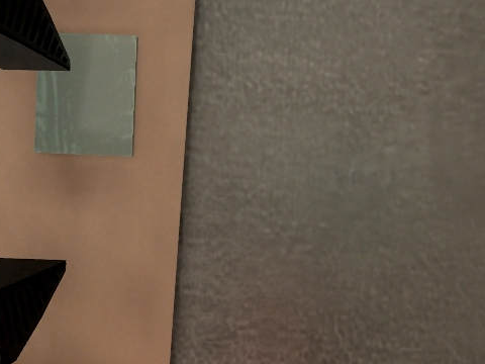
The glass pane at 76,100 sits 3.3 cm from the gripper's fingertips.
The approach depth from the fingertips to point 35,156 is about 1.7 cm.
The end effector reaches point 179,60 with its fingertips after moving 5.3 cm to the right, 4.7 cm up and 1.8 cm forward.
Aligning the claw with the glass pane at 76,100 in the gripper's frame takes 0.7 cm to the right and 2.9 cm up.
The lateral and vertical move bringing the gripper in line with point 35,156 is 1.2 cm to the left and 0.5 cm up.
